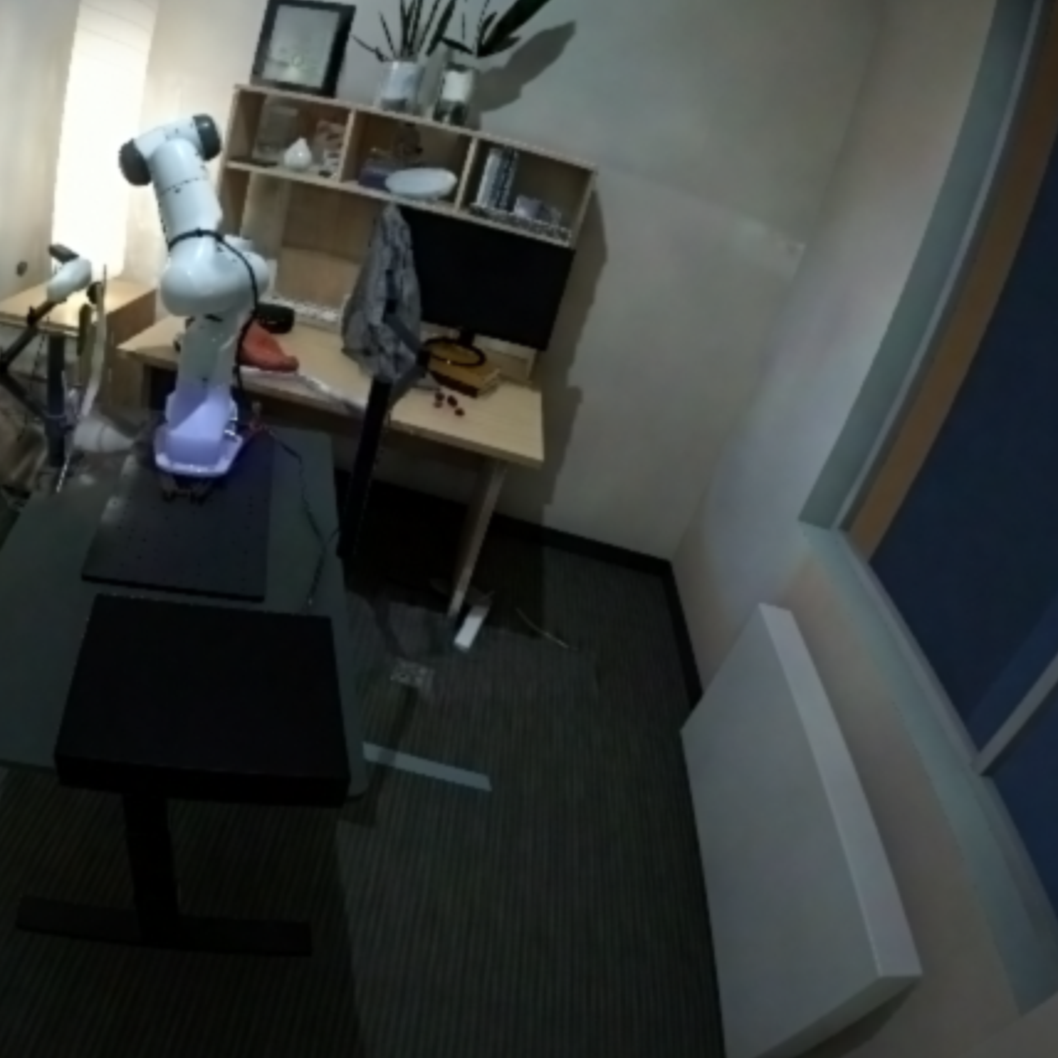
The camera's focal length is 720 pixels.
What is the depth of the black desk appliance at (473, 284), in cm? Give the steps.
Physical size: about 43.0 cm
Edges: (453, 365), (488, 225)
Size in pixels = sqrt((488 - 453)^2 + (365 - 225)^2) = 144 px
Distance from the camera = focal length * physical size / size in pixels = 720 * 43.0 / 144 = 215.0 cm
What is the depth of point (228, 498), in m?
1.316
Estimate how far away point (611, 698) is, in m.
2.252
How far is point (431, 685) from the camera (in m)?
2.107
